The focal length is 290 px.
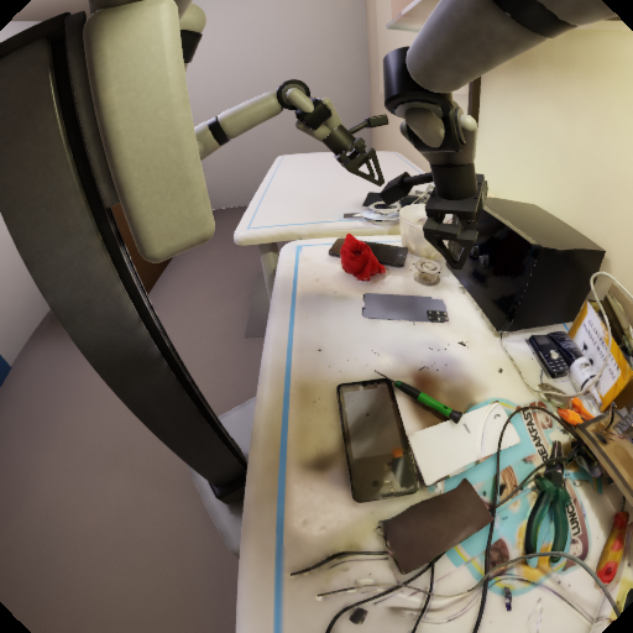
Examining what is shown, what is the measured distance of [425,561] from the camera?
0.21 m

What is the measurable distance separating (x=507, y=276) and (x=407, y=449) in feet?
1.00

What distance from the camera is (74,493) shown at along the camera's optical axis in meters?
0.82

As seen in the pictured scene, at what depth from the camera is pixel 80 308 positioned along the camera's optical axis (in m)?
0.27

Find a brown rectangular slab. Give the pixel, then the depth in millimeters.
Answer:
(427,537), 229 millimeters

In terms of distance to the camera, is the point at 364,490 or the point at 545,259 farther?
the point at 545,259

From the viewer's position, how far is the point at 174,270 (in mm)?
2094

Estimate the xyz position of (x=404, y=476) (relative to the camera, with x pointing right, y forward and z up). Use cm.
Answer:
(10.1, 29.0, -18.2)

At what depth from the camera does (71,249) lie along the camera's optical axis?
0.23 meters

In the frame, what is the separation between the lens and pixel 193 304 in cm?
174.4

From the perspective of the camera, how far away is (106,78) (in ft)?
0.48

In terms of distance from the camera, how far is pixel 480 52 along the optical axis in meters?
0.10

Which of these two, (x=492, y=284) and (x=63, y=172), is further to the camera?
(x=492, y=284)

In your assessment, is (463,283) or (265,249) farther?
(265,249)

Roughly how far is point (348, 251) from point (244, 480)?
638 mm

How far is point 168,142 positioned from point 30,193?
15.7cm

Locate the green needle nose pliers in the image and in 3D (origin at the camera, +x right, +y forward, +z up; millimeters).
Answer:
(553, 472), at (297, 246, -196)

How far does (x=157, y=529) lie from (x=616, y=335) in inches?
55.43

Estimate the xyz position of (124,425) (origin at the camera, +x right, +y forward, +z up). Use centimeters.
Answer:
(-90.1, 110.5, -51.3)

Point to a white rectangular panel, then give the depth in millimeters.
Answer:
(433, 458), 300 millimeters
